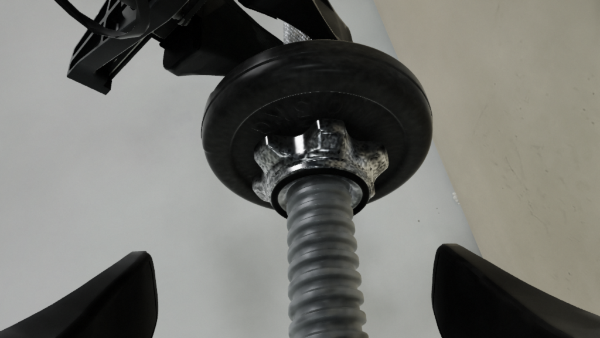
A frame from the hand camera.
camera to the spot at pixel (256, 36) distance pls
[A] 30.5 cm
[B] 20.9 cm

B

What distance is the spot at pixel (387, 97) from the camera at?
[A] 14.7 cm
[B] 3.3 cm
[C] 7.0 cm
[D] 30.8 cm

A

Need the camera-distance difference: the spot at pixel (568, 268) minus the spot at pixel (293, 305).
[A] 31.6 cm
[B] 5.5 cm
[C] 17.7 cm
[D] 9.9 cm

A

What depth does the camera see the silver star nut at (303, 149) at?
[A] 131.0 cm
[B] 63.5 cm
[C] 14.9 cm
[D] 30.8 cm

C

